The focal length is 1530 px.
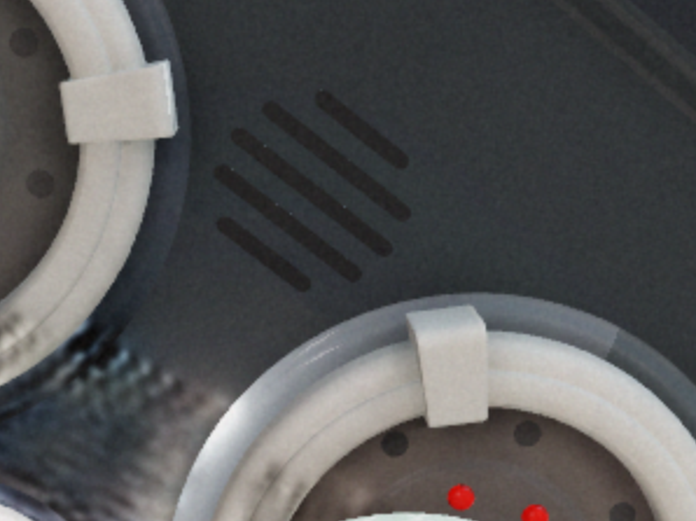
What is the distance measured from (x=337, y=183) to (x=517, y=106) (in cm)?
2.7

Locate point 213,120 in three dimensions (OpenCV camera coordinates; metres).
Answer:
(-0.019, -0.020, 0.217)

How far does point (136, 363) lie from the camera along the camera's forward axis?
0.222m

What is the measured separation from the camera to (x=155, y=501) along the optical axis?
22.6 centimetres

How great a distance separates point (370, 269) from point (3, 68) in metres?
0.059

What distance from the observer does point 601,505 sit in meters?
0.231

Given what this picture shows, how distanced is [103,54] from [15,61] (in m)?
0.014

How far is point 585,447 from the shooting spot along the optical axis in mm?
229

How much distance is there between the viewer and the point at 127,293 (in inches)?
8.61

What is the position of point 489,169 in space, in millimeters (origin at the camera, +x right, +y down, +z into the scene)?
(20, -13, 222)

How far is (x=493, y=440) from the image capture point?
22.7 centimetres

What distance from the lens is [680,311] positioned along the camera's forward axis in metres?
0.229

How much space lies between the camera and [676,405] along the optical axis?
0.230 metres

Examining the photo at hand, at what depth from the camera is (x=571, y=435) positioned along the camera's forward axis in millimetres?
228

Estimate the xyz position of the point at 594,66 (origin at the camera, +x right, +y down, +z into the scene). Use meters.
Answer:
(0.034, -0.027, 0.221)
